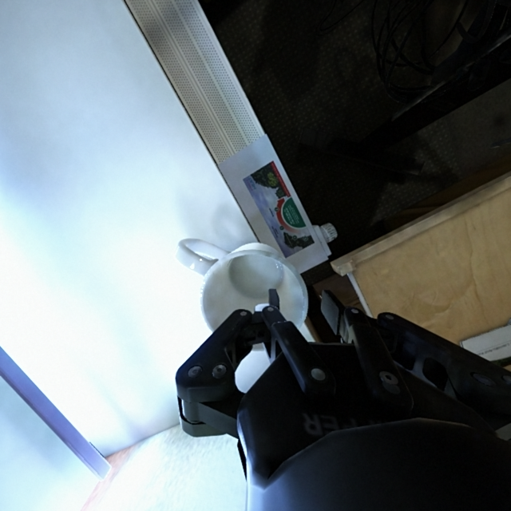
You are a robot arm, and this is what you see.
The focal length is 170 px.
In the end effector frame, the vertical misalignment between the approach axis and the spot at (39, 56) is 259 millimeters up.
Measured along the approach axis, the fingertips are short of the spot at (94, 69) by 77 millimeters.
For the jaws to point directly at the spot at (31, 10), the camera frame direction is up.
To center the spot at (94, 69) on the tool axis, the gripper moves 234 millimeters left and 244 millimeters up.
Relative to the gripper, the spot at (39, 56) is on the left.
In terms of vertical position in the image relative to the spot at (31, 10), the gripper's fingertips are further down.
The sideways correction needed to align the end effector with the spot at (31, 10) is 297 millimeters left.
